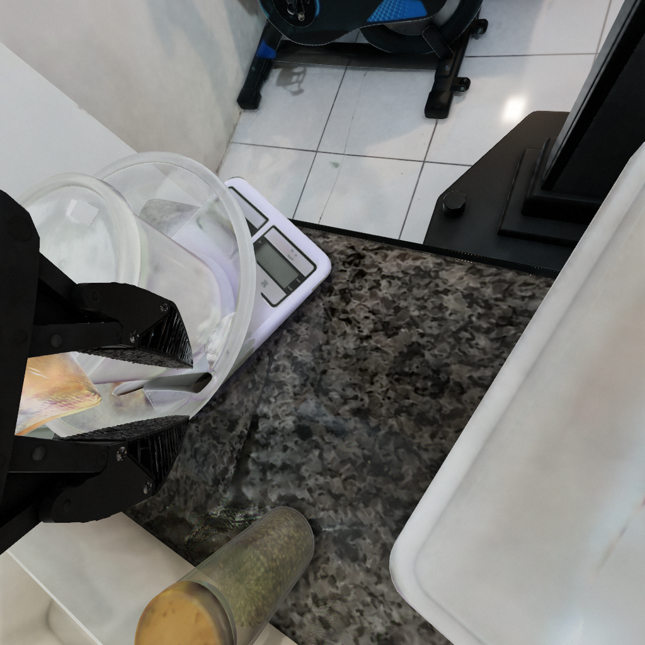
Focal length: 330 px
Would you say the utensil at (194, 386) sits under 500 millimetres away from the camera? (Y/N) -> Y
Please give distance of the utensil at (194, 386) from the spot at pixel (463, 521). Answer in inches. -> Looks like 7.2 inches.
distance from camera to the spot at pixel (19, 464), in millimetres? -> Somewhere near 80 millimetres.
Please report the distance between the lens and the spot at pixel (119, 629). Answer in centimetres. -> I'd say 21.7 centimetres.
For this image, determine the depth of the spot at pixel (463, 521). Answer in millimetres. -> 199 millimetres.
